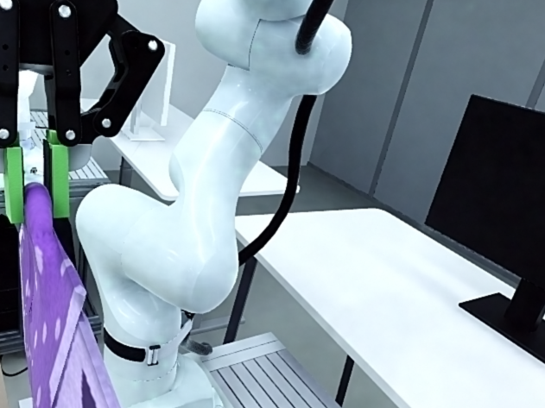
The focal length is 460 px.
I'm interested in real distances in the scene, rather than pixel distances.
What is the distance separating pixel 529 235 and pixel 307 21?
759mm

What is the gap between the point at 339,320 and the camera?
96.5cm

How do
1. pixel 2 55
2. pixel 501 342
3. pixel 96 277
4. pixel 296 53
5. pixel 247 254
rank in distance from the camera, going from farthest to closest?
1. pixel 501 342
2. pixel 247 254
3. pixel 96 277
4. pixel 296 53
5. pixel 2 55

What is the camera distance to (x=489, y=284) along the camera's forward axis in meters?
1.27

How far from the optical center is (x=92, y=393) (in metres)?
0.16

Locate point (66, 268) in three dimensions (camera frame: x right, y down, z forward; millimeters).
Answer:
(-86, 27, 185)

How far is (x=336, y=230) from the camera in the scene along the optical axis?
4.523 ft

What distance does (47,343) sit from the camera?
0.19 metres

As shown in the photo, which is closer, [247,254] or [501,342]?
[247,254]

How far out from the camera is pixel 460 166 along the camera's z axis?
3.720 feet

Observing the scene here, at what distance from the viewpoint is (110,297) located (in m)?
0.62

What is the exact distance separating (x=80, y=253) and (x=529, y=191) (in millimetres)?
1406

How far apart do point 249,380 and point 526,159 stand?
720mm

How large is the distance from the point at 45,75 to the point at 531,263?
3.415 ft

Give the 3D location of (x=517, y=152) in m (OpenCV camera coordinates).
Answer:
(0.499, -0.108, 1.032)

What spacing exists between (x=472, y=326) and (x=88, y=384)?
3.407 feet

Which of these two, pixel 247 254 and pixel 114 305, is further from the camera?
pixel 247 254

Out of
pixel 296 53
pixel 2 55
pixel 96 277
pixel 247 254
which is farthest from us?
pixel 247 254

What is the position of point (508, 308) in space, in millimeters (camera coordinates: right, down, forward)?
(508, 229, 1097)

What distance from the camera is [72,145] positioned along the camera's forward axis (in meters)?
0.22

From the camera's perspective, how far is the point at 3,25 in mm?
190

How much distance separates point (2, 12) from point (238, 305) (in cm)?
119.8
